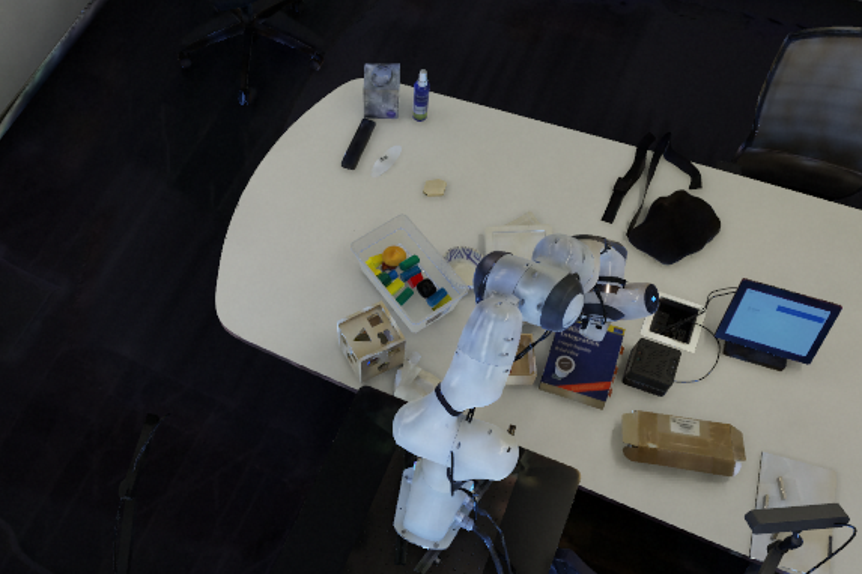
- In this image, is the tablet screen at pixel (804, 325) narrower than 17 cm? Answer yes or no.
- No
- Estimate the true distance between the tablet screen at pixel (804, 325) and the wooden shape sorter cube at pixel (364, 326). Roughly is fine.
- Approximately 118 cm
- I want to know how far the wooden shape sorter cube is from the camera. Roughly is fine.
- Approximately 210 cm
